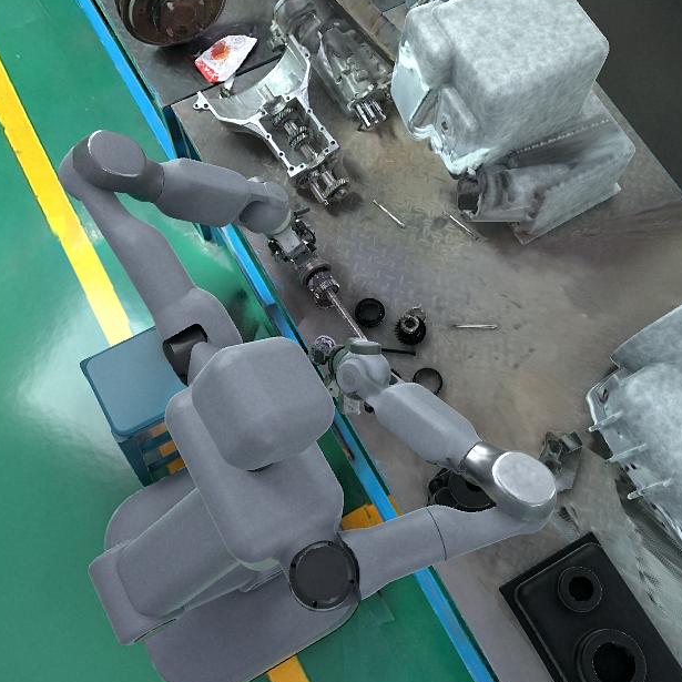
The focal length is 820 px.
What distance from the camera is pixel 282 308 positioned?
2.664 metres

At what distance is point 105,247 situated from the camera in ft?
8.945

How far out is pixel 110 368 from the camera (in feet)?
6.927

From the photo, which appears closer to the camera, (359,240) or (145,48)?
(359,240)

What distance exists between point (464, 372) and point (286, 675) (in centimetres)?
106.7

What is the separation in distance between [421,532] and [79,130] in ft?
7.153

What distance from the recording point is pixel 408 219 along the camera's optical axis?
1.962 metres

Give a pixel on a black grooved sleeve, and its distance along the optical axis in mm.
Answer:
[359, 316], 1849 mm

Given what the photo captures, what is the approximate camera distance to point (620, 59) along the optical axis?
119.01 inches

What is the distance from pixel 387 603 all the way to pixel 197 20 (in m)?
1.652

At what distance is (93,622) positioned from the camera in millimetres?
2329

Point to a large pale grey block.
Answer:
[468, 73]

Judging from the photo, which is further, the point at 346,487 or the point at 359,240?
the point at 346,487

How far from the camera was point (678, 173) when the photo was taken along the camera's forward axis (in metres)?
2.863

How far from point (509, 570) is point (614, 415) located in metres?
0.387

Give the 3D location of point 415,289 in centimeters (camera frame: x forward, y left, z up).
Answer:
(190.0, -17.2, 11.8)

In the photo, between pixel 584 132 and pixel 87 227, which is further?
pixel 87 227

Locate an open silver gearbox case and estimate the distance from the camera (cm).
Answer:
(280,112), 194.7 cm

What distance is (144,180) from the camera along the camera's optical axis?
137.4 cm

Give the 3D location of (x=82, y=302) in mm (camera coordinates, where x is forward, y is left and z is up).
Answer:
(2659, 835, 125)
